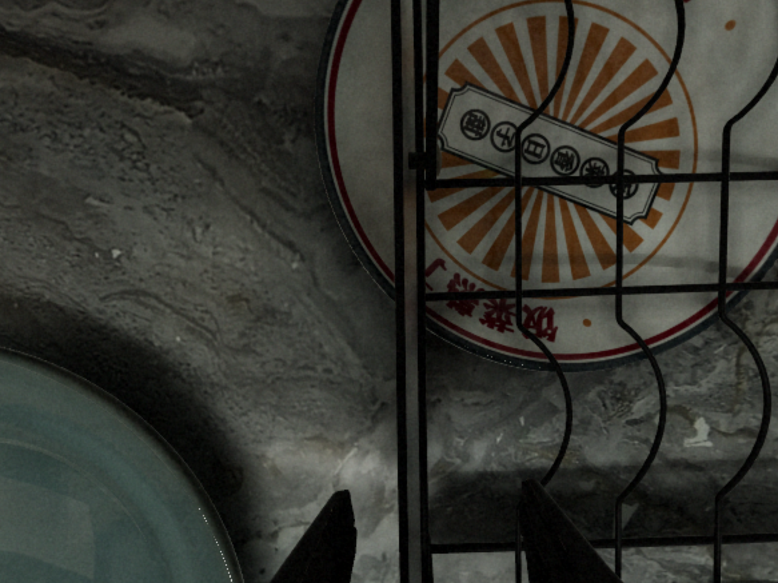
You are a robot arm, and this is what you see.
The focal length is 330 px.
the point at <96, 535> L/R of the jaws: Left.
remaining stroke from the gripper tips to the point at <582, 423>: 4cm.
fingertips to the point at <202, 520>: Left by 8cm; down by 3cm; forward by 1cm.
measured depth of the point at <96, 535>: 13cm.
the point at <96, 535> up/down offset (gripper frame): Down by 5cm.
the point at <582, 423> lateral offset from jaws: Right by 6cm.
